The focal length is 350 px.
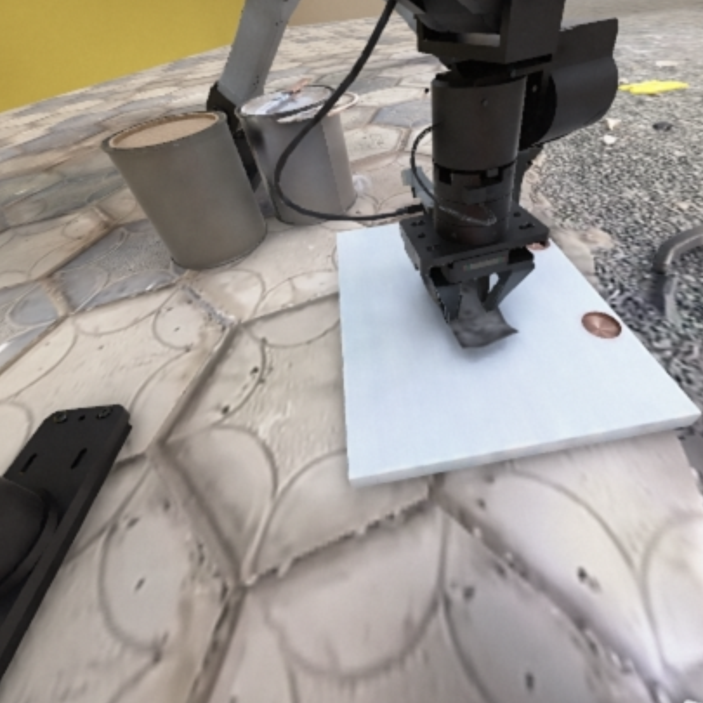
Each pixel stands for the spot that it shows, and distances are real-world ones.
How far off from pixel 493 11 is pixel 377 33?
7.3cm

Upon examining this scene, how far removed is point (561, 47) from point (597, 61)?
0.123ft

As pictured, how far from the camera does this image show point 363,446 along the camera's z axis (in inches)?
10.93

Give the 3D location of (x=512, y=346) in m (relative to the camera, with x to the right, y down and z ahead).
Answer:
(0.147, -0.008, 0.299)

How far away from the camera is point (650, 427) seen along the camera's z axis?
248 millimetres

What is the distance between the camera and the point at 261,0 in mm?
395

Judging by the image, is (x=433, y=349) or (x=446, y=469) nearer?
(x=446, y=469)

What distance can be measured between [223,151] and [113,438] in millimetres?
317

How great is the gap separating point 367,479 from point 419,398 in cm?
6.9

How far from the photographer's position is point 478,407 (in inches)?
10.85

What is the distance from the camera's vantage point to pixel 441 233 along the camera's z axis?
9.63 inches

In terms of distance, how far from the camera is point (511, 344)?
0.300 m

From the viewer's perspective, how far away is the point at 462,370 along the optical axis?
0.971ft

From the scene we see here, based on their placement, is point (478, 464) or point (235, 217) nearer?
point (478, 464)

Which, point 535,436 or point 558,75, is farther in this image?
point 535,436

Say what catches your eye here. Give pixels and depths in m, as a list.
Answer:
- grey can (200, 193): 0.408 m

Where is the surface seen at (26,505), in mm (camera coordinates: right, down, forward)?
(-200, 89, 275)

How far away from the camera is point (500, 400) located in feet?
0.901
